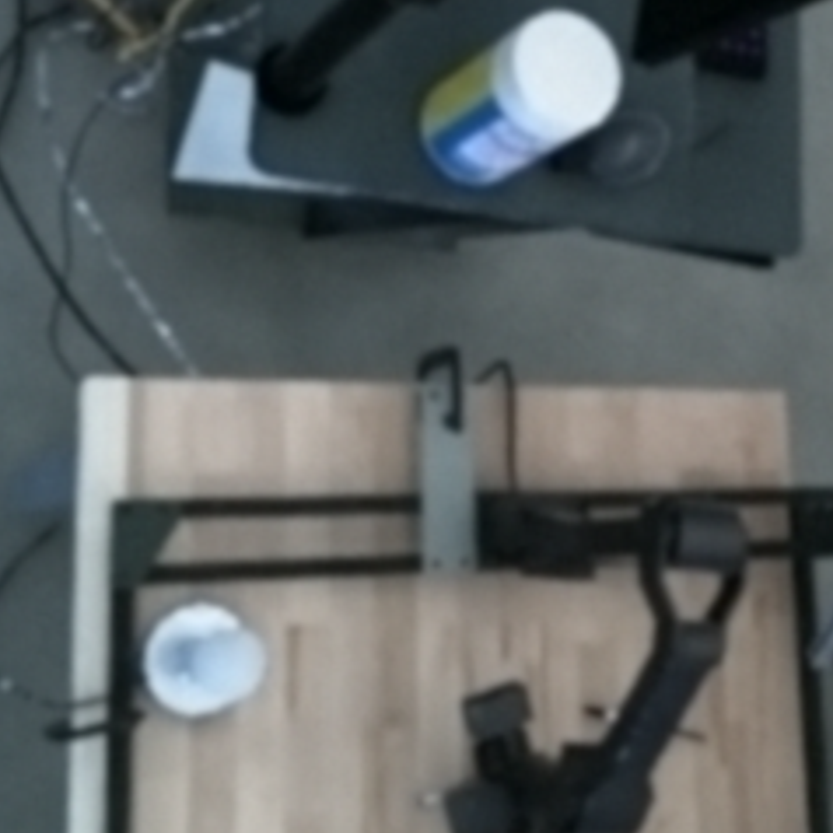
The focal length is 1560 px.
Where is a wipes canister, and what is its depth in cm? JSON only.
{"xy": [530, 82], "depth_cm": 133.3}
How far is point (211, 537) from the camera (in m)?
1.47
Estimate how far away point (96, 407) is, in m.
1.44
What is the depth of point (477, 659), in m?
1.57
